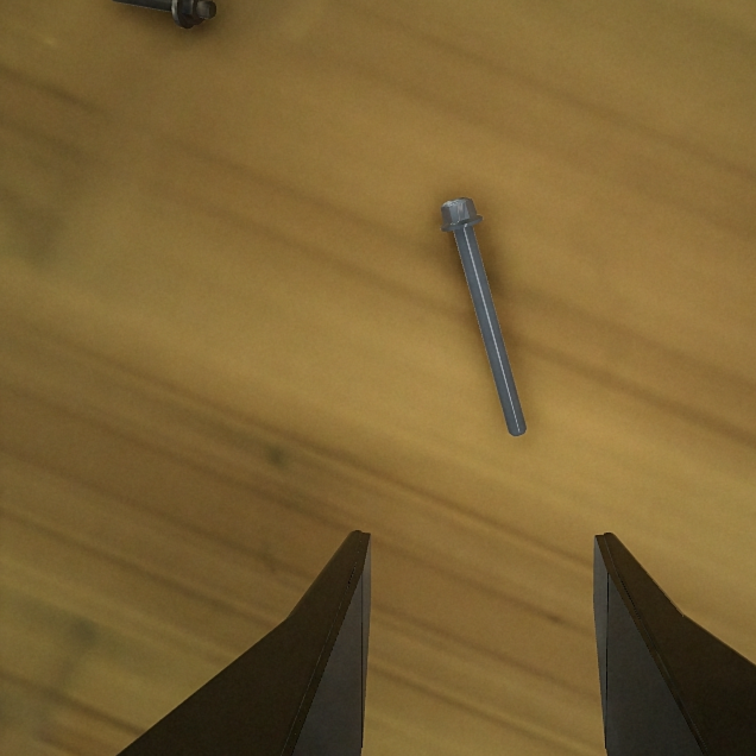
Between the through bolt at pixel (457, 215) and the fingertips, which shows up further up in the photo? the through bolt at pixel (457, 215)
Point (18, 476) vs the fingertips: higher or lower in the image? higher
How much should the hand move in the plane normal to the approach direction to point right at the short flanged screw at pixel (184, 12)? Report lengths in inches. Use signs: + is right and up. (-2.6, 4.0)
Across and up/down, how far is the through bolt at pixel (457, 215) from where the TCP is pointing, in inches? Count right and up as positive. (-0.2, 2.2)
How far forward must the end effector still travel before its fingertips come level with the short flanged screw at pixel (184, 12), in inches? 3.4
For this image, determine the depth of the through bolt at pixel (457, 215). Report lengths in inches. 8.5
